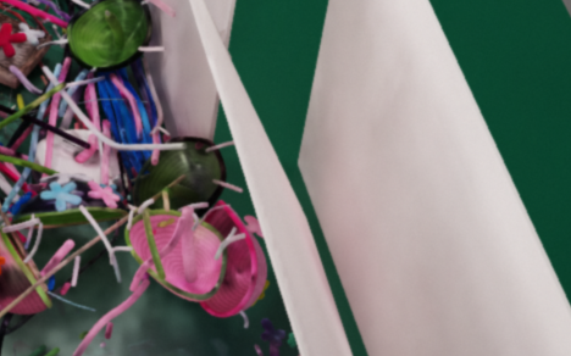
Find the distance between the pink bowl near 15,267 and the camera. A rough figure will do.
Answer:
278 cm.
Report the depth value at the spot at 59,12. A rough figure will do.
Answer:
324 cm.
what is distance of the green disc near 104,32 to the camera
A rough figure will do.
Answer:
318 cm.
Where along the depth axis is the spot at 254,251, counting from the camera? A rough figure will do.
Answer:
279 cm.
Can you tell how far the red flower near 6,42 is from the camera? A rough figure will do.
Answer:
314 cm.
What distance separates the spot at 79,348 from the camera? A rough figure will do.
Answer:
275 cm.
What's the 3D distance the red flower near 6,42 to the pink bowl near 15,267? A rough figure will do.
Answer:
45 cm.
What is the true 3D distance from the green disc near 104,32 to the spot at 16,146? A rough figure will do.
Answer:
22 cm.
